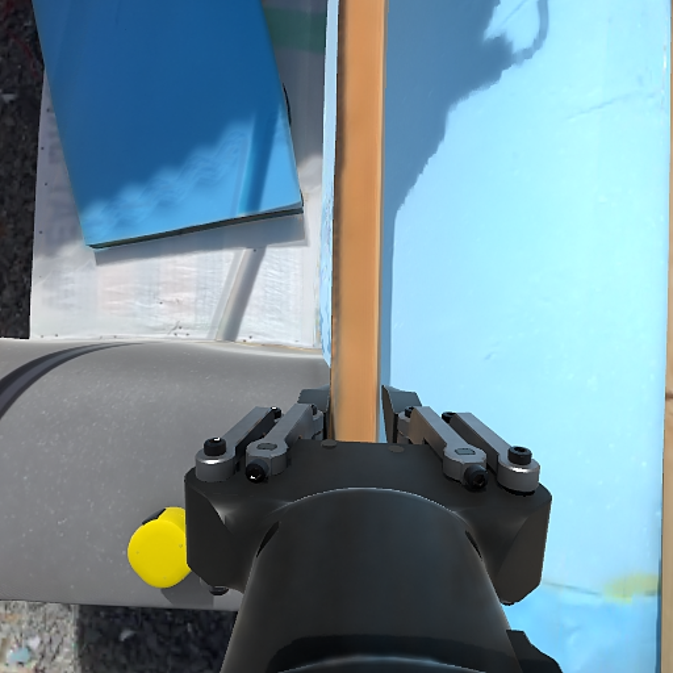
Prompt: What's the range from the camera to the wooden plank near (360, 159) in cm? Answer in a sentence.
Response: Its depth is about 20.3 cm.

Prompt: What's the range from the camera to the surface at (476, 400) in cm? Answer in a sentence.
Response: Its depth is about 30.2 cm.

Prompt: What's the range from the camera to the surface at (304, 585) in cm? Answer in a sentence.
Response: Its depth is about 6.7 cm.

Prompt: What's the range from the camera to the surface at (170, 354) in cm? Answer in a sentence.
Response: Its depth is about 58.0 cm.

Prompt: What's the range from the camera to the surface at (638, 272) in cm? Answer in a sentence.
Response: Its depth is about 27.1 cm.

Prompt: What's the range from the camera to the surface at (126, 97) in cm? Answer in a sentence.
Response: Its depth is about 79.1 cm.

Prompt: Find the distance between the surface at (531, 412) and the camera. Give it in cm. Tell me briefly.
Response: Looks like 28.7 cm.

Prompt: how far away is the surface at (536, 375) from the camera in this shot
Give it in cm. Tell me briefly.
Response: Approximately 28.6 cm.

